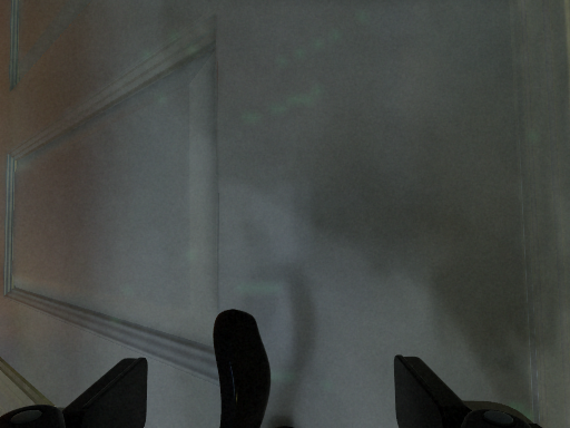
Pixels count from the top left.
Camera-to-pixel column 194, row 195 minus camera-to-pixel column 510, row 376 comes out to 15.1 cm.
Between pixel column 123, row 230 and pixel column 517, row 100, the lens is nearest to pixel column 517, row 100.
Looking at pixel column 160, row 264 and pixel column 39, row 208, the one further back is pixel column 39, row 208.
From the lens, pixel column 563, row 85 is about 13.7 cm away.
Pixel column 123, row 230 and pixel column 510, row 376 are 32.3 cm apart.
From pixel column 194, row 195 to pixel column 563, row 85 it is 22.4 cm.
